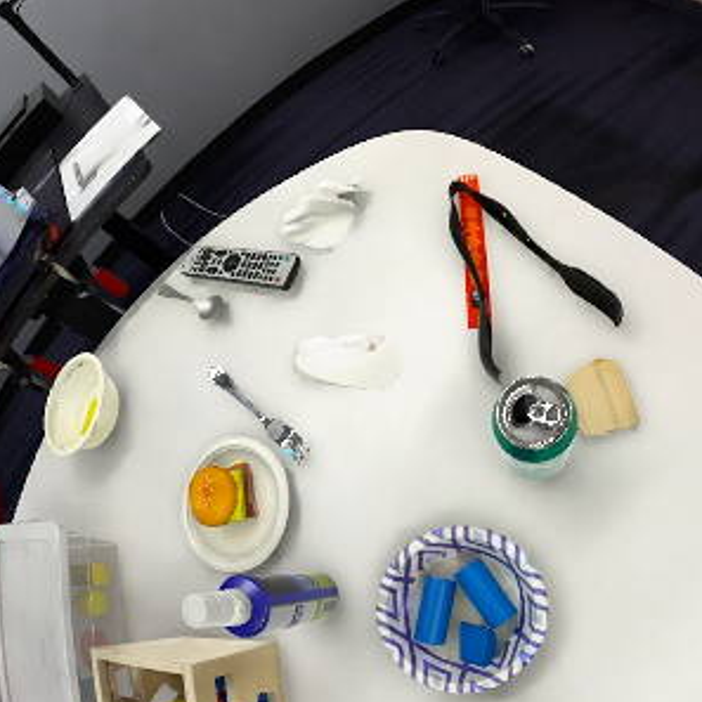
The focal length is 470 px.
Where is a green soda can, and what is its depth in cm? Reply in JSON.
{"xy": [547, 440], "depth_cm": 31.6}
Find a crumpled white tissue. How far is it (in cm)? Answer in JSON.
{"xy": [303, 218], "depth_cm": 59.8}
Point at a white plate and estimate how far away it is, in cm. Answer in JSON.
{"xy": [273, 497], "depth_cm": 49.0}
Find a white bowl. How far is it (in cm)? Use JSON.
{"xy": [67, 398], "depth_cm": 61.1}
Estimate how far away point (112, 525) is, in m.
0.550
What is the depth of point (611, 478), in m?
0.402
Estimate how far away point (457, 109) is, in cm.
163.1
